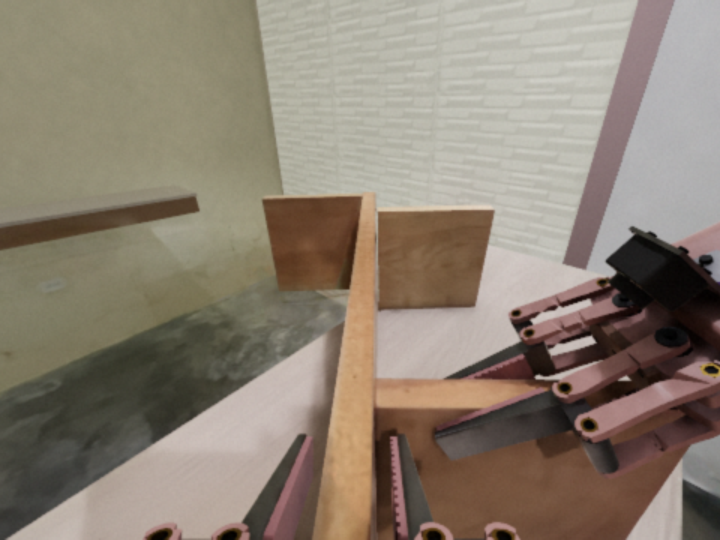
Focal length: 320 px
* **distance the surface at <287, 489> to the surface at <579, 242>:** 148 centimetres.
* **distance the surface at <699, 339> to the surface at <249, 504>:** 34 centimetres.
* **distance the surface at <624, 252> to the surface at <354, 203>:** 43 centimetres.
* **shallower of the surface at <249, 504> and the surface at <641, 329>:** The surface at <641, 329>.
